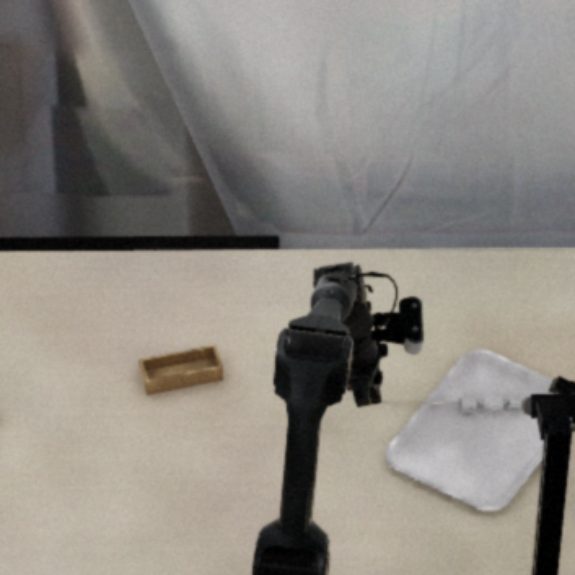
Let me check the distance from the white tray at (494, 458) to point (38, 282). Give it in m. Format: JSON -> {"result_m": 0.77}
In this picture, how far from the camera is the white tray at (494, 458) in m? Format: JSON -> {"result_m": 4.38}
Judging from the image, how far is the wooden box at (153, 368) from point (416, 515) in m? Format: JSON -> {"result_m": 0.47}
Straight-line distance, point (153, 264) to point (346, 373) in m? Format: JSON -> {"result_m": 0.76}
